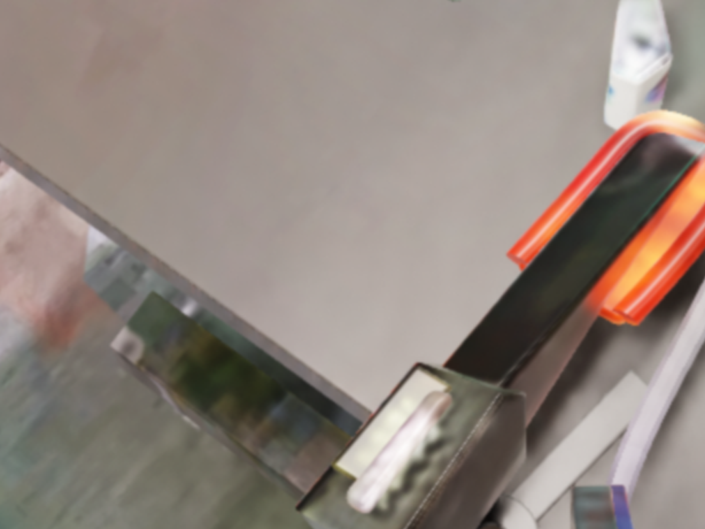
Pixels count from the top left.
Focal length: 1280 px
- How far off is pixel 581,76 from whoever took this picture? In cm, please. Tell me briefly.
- Roughly 27.7cm.
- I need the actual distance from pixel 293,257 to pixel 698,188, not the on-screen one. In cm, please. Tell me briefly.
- Looks like 8.3cm.
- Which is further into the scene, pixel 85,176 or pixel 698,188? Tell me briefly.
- Pixel 85,176.
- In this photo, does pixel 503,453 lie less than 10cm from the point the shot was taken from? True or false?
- false
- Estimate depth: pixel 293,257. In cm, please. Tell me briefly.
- 26.7cm.
